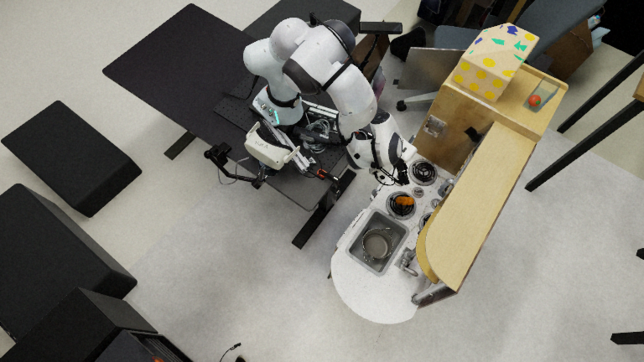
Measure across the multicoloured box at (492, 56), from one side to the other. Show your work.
True size ≈ 18.6 cm
Edges: (472, 42), (515, 73)
Size in the image = sqrt((515 - 472)^2 + (73 - 42)^2) = 53 px
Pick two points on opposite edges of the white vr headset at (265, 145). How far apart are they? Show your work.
True size ≈ 20.2 cm
Edges: (246, 134), (290, 160)
Size in the image = sqrt((290 - 246)^2 + (160 - 134)^2) = 51 px
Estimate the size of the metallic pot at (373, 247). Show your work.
True size ≈ 13.4 cm
Edges: (362, 245), (393, 243)
Size in the image = sqrt((393 - 362)^2 + (245 - 243)^2) = 31 px
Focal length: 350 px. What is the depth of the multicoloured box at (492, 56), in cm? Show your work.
Depth = focal length * true size / size in the image = 350 * 18.6 / 53 = 122.8 cm
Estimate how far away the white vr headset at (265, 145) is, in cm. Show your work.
Depth = focal length * true size / size in the image = 350 * 20.2 / 51 = 138.6 cm
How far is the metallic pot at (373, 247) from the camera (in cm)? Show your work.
Depth = focal length * true size / size in the image = 350 * 13.4 / 31 = 151.3 cm
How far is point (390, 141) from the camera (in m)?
1.131
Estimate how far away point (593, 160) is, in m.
2.370
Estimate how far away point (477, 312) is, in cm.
191.8
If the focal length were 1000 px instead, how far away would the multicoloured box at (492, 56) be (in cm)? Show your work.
Depth = focal length * true size / size in the image = 1000 * 18.6 / 53 = 350.9 cm
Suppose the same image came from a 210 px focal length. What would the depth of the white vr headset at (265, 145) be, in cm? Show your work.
Depth = focal length * true size / size in the image = 210 * 20.2 / 51 = 83.2 cm
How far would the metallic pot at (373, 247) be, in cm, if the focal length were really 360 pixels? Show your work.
Depth = focal length * true size / size in the image = 360 * 13.4 / 31 = 155.6 cm
